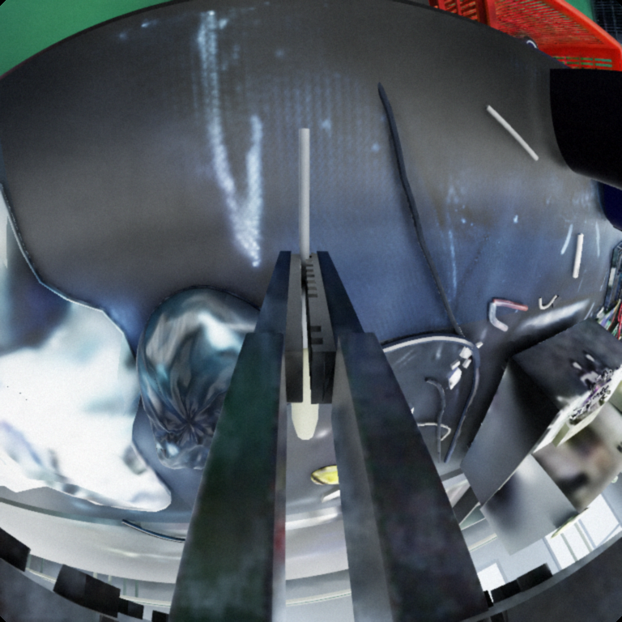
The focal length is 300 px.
The camera sees the white rod at pixel 534,157 at a depth of 14.0 cm.
The camera sees the grey box at pixel 518,420 at a depth of 20.9 cm.
The camera sees the black cord at pixel 389,109 at a depth of 11.8 cm.
The camera sees the spot at pixel 36,403 at a depth of 13.6 cm.
The camera sees the spot at pixel 33,191 at a depth of 10.2 cm.
The camera sees the spot at pixel 394,26 at a depth of 9.6 cm.
